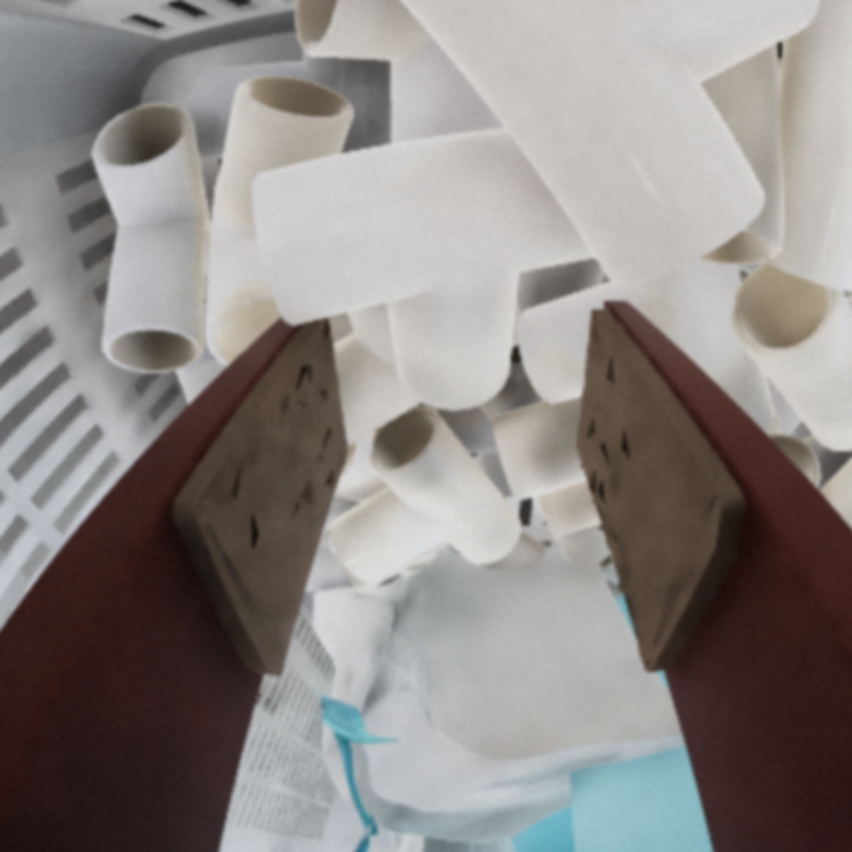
Measure the gap from the fingertips to the spot at column 242, row 43. I need it in cm. Roughly is fine. Number only. 8
left/right + up/down from the tool axis to the spot at column 77, row 113
I need it in cm. Roughly is fine. Number only. Positive means right and down. (-8, -5)
Suppose you drive the end effector forward by 5 centimeters. Would you still come up short of the spot at column 573, row 499? No
With depth held fixed, what translation aligns the gripper with the spot at column 573, row 499? I need it in cm. Roughly is fine. Number only. Count right and down as positive. (+3, +4)
Could you estimate how far the spot at column 77, row 113 is from the camera? I need it in cm. Roughly is fine. Number only. 7
